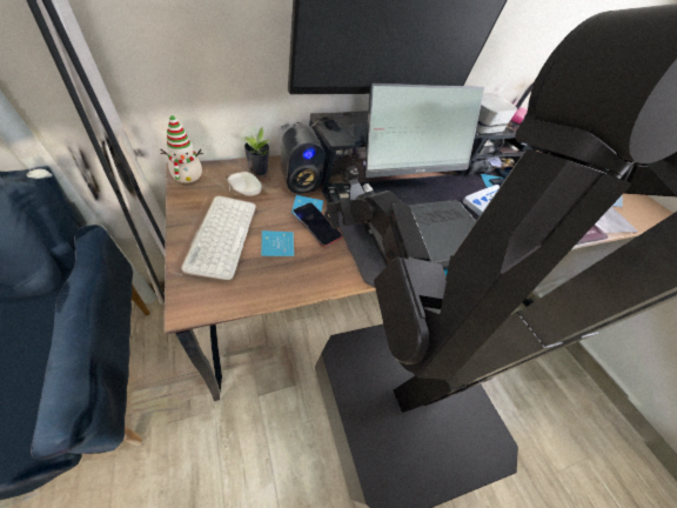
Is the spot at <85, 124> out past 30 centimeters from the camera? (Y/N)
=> Y
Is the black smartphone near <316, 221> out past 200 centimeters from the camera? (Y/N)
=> N
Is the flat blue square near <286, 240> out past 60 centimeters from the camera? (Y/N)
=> Y
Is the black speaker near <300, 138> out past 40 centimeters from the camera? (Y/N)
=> Y
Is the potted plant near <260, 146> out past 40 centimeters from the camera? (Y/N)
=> Y
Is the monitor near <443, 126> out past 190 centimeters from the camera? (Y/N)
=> N
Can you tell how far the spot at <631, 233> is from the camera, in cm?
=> The spot at <631, 233> sits 114.8 centimeters from the camera.
